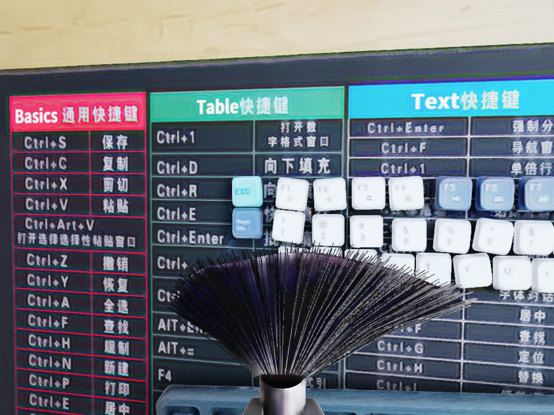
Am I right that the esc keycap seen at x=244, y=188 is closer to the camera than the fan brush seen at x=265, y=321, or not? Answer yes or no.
No.
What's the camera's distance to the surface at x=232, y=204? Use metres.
Somewhere near 0.234m.
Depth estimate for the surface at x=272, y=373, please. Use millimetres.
The camera is 89mm from the surface at x=272, y=373.
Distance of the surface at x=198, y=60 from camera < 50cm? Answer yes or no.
Yes.
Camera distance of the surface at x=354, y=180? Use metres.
It's roughly 0.213m from the lens.
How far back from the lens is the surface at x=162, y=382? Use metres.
Maybe 0.246m.
